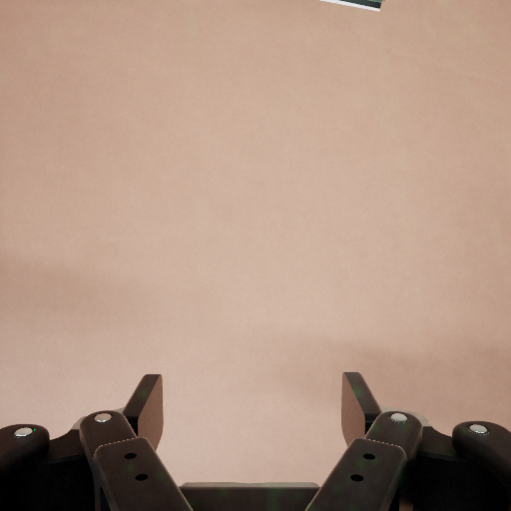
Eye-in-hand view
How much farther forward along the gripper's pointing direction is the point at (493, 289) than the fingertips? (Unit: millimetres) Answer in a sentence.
Along the gripper's pointing direction, the point at (493, 289) lies ahead of the fingertips by 161 mm.
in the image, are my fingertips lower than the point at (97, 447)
No.
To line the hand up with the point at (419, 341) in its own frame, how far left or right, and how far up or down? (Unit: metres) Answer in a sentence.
In the gripper's own frame, pointing the fingers straight at the point at (419, 341) calls for a shift of 0.107 m right and 0.026 m down.
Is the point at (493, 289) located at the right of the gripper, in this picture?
yes
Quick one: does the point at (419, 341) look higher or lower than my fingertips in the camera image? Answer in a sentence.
In the camera image, the point at (419, 341) appears higher than the fingertips.
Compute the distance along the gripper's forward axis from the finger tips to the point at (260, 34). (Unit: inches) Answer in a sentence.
The point at (260, 34) lies ahead of the gripper tips, along the gripper axis, by 9.1 in.
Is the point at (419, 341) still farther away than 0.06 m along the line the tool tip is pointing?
yes
